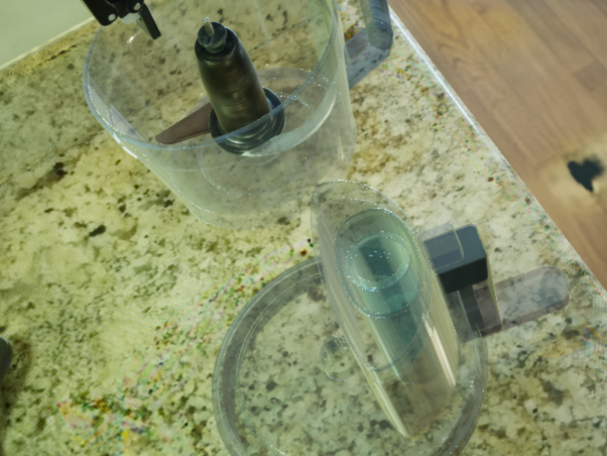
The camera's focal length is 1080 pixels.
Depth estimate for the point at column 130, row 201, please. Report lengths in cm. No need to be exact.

About 95 cm.

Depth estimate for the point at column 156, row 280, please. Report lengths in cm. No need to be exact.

About 89 cm.

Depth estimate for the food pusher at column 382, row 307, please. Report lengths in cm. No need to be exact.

About 65 cm.

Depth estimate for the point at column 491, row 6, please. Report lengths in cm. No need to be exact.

About 221 cm.

